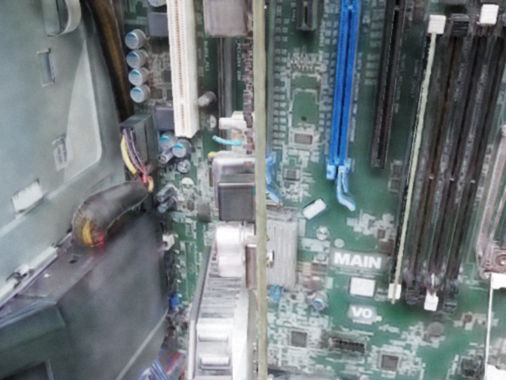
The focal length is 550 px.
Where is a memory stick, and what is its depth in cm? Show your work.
Pixel: (411, 175)
Edges: (391, 303), (434, 27)
Span in the image = √((434 - 391)² + (303 - 27)²) = 279 px
True span ≈ 13.3 cm
Depth = focal length × true span / span in the image = 550 × 13.3 / 279 = 26.2 cm
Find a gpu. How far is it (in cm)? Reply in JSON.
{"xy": [230, 319], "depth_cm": 11.0}
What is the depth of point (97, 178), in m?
0.290
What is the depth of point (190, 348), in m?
0.106
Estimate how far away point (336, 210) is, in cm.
30.5
